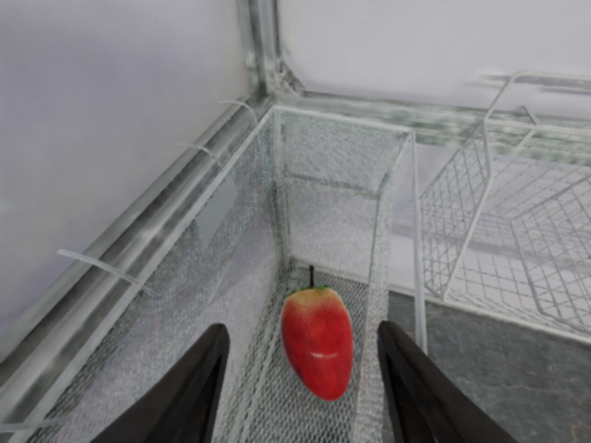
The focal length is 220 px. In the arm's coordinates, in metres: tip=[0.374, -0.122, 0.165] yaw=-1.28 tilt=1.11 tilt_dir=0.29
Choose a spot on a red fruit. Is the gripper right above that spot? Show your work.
Red fruit: at (314, 362)
Where the gripper would land: (300, 355)
Error right in the picture ≈ 0.009 m
Error up in the picture ≈ -0.005 m
Picture right, in the arm's axes = (cos(yaw), sin(yaw)) = (cos(-1.28), sin(-1.28)) = (0.287, -0.958)
Picture up, in the arm's axes = (-sin(yaw), cos(yaw)) = (0.958, 0.287)
Move = error right * picture right + error up * picture up = 0.009 * (0.287, -0.958) + (-0.005) * (0.958, 0.287) = (-0.002, -0.010) m
Goal = tip + move = (0.374, -0.122) + (-0.002, -0.010) = (0.372, -0.132) m
Length of the move = sqrt((-0.002)^2 + (-0.010)^2) = 0.010 m
Lined up (within 0.02 m)? 0.010 < 0.02, so yes
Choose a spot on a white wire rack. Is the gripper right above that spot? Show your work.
White wire rack: at (482, 125)
Where the gripper would land: (300, 355)
Error right in the picture ≈ 0.154 m
Error up in the picture ≈ 0.159 m
Picture right, in the arm's axes = (cos(yaw), sin(yaw)) = (cos(-1.28), sin(-1.28)) = (0.287, -0.958)
Picture up, in the arm's axes = (-sin(yaw), cos(yaw)) = (0.958, 0.287)
Move = error right * picture right + error up * picture up = 0.154 * (0.287, -0.958) + 0.159 * (0.958, 0.287) = (0.197, -0.102) m
Goal = tip + move = (0.374, -0.122) + (0.197, -0.102) = (0.571, -0.224) m
Length of the move = sqrt(0.197^2 + (-0.102)^2) = 0.222 m
Lined up (within 0.02 m)? 0.222 >= 0.02, so no
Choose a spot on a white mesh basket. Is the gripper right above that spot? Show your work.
White mesh basket: at (206, 222)
Where the gripper would land: (300, 355)
Error right in the picture ≈ -0.065 m
Error up in the picture ≈ 0.073 m
Picture right, in the arm's axes = (cos(yaw), sin(yaw)) = (cos(-1.28), sin(-1.28)) = (0.287, -0.958)
Picture up, in the arm's axes = (-sin(yaw), cos(yaw)) = (0.958, 0.287)
Move = error right * picture right + error up * picture up = -0.065 * (0.287, -0.958) + 0.073 * (0.958, 0.287) = (0.051, 0.083) m
Goal = tip + move = (0.374, -0.122) + (0.051, 0.083) = (0.425, -0.039) m
Length of the move = sqrt(0.051^2 + 0.083^2) = 0.097 m
Lined up (within 0.02 m)? 0.097 >= 0.02, so no
